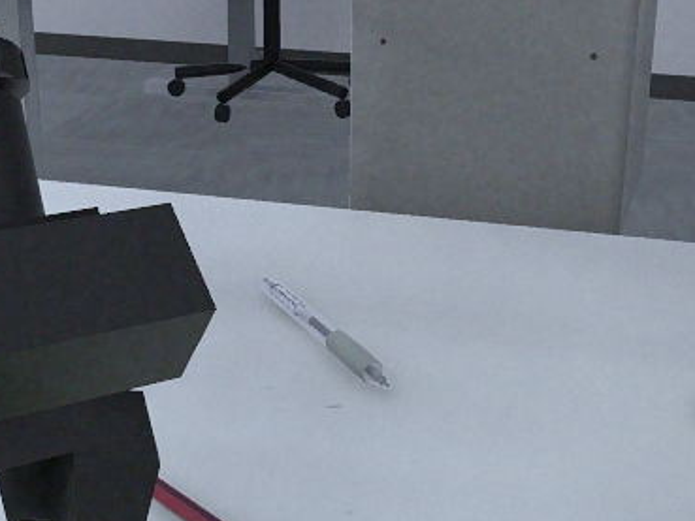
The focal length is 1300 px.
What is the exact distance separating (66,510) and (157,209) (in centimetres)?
9.0

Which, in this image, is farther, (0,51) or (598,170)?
(598,170)

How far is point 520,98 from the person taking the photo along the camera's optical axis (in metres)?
0.831

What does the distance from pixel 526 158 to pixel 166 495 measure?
0.426 meters

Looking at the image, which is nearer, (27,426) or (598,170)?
(27,426)

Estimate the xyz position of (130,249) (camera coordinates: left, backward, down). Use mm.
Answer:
(36, -217, -2)

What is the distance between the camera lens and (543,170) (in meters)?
0.843

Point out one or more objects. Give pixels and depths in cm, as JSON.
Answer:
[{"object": "pen", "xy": [328, 337], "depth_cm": 62.1}]

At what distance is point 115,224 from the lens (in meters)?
0.218

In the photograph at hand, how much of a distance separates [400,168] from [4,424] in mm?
619

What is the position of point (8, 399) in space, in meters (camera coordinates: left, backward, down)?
(0.055, -0.212, 0.023)

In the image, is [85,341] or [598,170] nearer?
[85,341]

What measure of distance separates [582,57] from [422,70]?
0.340ft

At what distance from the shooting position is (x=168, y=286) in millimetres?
215

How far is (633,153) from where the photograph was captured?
2.894 feet

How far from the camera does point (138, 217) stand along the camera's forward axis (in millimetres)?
221

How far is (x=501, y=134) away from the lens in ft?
2.766

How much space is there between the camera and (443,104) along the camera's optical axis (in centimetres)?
84.8
